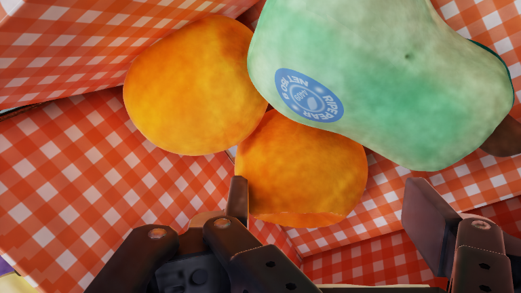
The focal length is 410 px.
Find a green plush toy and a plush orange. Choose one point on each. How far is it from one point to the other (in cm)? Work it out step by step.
Green plush toy: pixel (399, 69), depth ≈ 11.1 cm
Plush orange: pixel (184, 81), depth ≈ 13.6 cm
Offset across the image ≈ 6.2 cm
Depth offset = 13.6 - 11.1 = 2.5 cm
Distance = √(offset across the image² + depth offset²) = √(6.2² + 2.5²) = 6.7 cm
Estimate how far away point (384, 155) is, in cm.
13.5
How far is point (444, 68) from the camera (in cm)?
11.5
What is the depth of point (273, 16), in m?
0.111
